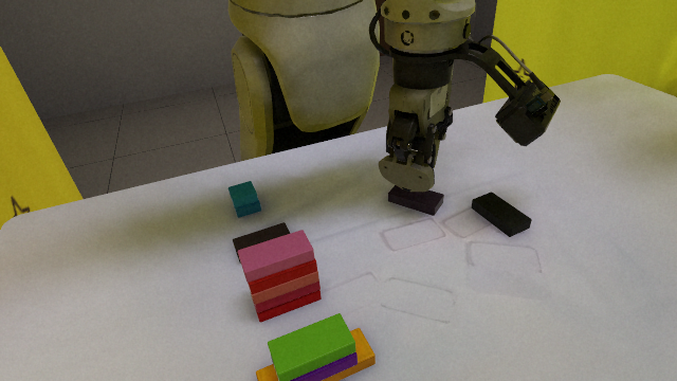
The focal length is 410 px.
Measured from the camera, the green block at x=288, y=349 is 0.297 metres away.
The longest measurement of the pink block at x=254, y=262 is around 0.059 metres.
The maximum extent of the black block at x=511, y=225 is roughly 0.062 metres.
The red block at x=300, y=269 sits 0.349 metres from the camera.
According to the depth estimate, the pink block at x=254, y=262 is 0.336 metres from the camera.
